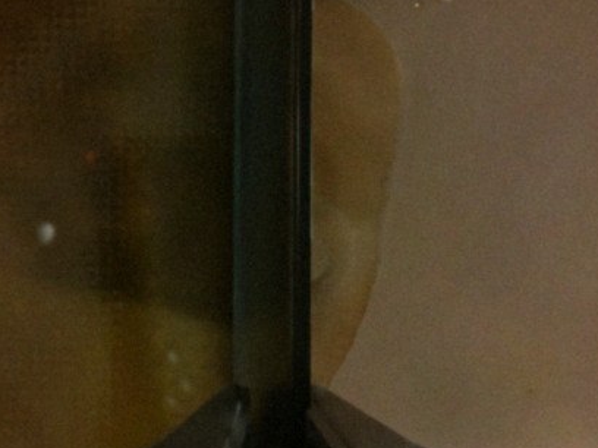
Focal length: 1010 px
> If you measured from the camera, would the spot at pixel x=556, y=221 or the spot at pixel x=132, y=193 be closer?
the spot at pixel x=132, y=193
> How far back from the lens is the spot at pixel x=25, y=265 in millimetres?
130 millimetres
> What is the depth value of the spot at pixel x=422, y=271 in millimetres?
194 millimetres
